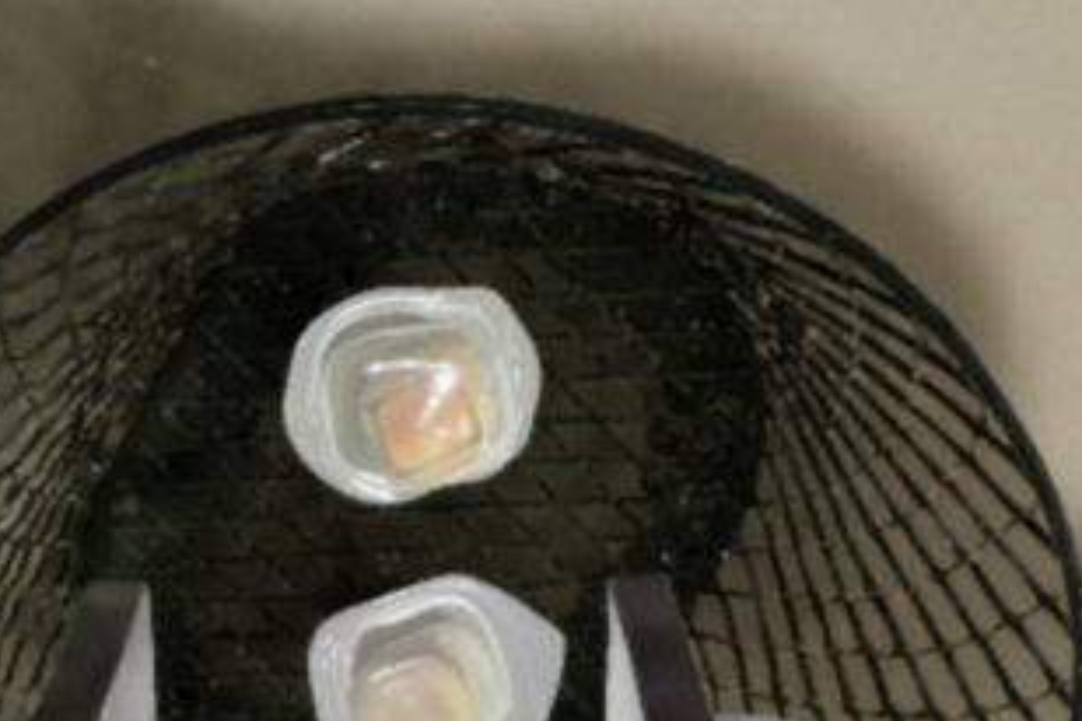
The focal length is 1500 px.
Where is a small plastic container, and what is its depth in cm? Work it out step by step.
Pixel: (435, 365)
Edges: (288, 395), (539, 395)
Apparent size = 539 − 288 = 251 px
Real size ≈ 4.6 cm
Depth = focal length × real size ÷ apparent size = 1500 × 4.6 ÷ 251 = 27.5 cm
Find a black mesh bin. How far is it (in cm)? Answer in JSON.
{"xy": [176, 484], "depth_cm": 29.5}
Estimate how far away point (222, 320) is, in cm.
28.8
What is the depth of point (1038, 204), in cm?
28.4
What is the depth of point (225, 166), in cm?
28.4
